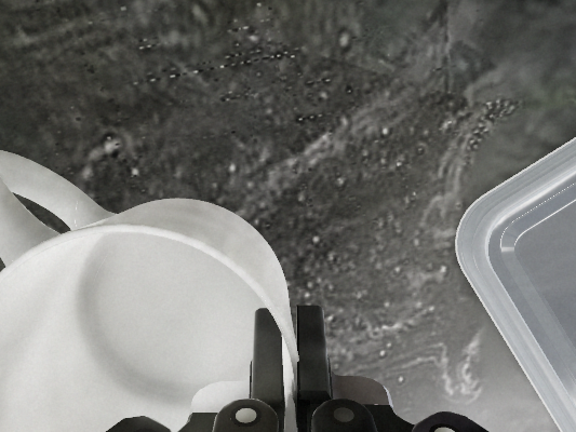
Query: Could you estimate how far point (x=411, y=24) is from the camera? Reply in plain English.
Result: That's 9.9 in.
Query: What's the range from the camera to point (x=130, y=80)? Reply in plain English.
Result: About 9.8 in.
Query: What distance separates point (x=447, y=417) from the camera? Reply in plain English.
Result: Roughly 4.4 in from the viewpoint.
